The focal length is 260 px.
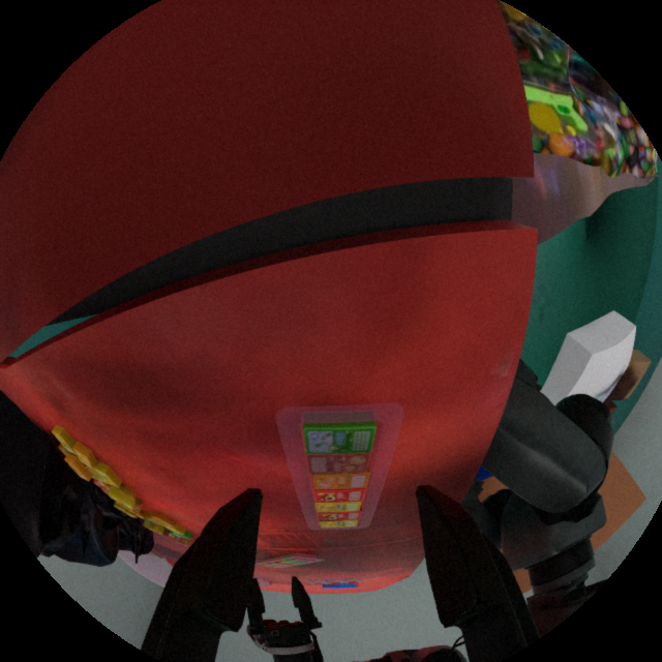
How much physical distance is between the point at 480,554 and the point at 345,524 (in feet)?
0.42

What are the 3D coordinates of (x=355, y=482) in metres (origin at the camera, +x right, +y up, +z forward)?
(0.011, -0.069, 0.103)

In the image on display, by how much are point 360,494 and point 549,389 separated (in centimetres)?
144.9

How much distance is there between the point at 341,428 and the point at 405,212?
74 mm

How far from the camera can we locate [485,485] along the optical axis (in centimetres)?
43.1

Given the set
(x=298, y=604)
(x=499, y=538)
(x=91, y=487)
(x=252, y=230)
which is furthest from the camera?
(x=499, y=538)

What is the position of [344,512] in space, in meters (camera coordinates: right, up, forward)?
(0.008, -0.106, 0.124)

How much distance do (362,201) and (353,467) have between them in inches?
3.90

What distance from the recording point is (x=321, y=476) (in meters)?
0.10

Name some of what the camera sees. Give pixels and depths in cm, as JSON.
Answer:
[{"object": "filled clear tray", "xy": [335, 442], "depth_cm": 8.6}]

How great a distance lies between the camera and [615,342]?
0.68 metres

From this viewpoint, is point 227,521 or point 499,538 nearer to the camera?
point 227,521

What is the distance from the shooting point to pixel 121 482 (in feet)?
0.46

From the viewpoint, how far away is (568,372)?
858mm

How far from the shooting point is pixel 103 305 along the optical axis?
8.5 cm

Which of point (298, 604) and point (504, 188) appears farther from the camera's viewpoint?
point (298, 604)

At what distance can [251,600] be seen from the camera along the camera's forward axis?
17.9cm

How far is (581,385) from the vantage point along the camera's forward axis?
0.80 metres
